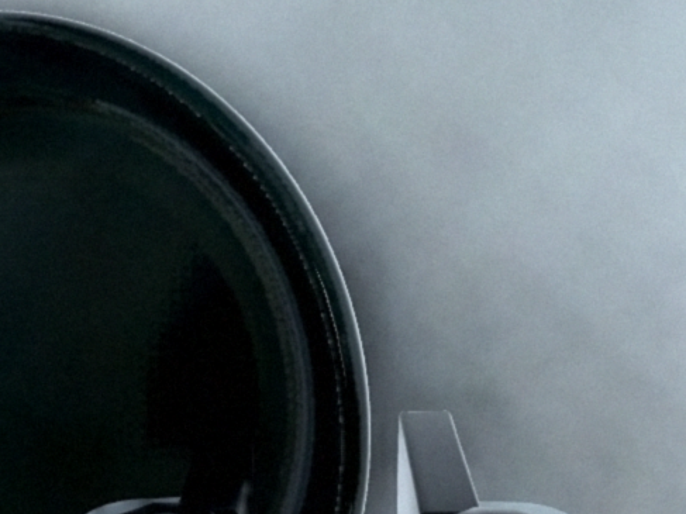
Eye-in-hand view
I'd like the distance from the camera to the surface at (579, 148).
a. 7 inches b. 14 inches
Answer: a
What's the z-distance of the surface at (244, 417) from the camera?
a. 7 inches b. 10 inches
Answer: a
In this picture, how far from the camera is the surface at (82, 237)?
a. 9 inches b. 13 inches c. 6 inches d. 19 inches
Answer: a
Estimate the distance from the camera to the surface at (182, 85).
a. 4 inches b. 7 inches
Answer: b
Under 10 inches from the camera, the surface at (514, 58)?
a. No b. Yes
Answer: b
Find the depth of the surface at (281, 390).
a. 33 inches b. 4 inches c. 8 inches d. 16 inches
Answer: c
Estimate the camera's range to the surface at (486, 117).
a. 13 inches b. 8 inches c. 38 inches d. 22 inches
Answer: b
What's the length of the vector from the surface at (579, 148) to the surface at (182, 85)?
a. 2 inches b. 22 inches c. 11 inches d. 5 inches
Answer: a
